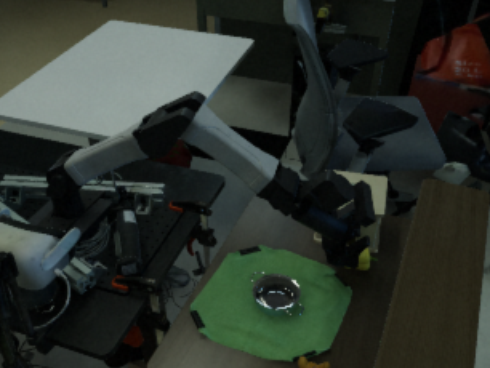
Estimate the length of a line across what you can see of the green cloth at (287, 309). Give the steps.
Physical size ≈ 29.9 cm
Edge pixels: (208, 280), (339, 329)
Apparent size = sqrt((339 - 208)^2 + (329 - 280)^2) = 140 px
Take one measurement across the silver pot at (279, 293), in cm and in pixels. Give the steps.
Physical size ≈ 10.2 cm
Edge pixels: (253, 295), (300, 291)
Apparent size = sqrt((300 - 253)^2 + (295 - 291)^2) = 47 px
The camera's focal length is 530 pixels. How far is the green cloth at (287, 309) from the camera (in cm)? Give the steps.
Distance = focal length * physical size / apparent size = 530 * 29.9 / 140 = 113.2 cm
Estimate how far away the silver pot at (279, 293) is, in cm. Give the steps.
Distance = focal length * physical size / apparent size = 530 * 10.2 / 47 = 115.0 cm
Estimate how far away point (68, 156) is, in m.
1.12
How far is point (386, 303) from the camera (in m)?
1.11
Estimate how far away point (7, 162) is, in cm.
143.3
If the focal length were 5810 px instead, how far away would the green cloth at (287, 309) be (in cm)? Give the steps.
Distance = focal length * physical size / apparent size = 5810 * 29.9 / 140 = 1240.8 cm
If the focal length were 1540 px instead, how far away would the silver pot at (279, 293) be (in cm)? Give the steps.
Distance = focal length * physical size / apparent size = 1540 * 10.2 / 47 = 334.2 cm
